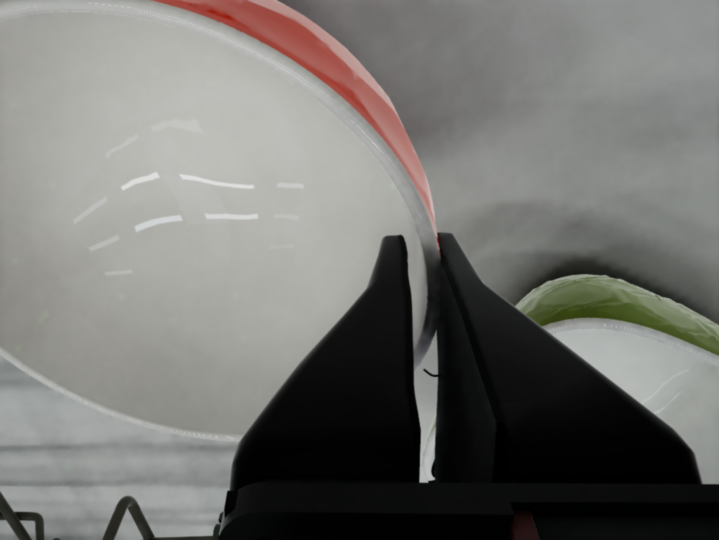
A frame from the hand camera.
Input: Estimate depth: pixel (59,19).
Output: 6.4 inches
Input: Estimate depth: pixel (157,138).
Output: 8.1 inches
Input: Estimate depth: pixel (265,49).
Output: 5.0 inches
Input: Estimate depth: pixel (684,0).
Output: 8.3 inches
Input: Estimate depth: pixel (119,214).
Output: 8.3 inches
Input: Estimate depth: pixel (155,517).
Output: 15.5 inches
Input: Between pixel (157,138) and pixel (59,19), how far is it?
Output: 1.8 inches
